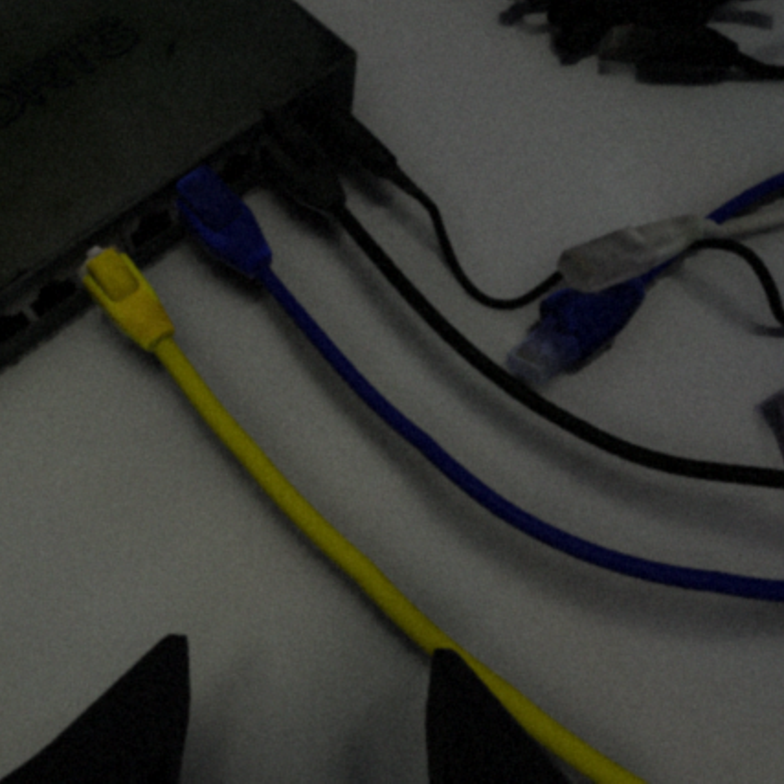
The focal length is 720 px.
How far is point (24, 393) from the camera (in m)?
0.183
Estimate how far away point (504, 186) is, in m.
0.209
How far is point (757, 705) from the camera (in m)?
0.157
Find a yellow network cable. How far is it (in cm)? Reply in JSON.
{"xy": [283, 498], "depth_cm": 16.0}
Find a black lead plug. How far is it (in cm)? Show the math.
Position in the image: (680, 37)
Edge pixels: (605, 34), (738, 46)
Apparent size = √((738 - 605)² + (46 - 34)²) = 134 px
True size ≈ 3.9 cm
Distance = focal length × true size / apparent size = 720 × 3.9 / 134 = 21.0 cm
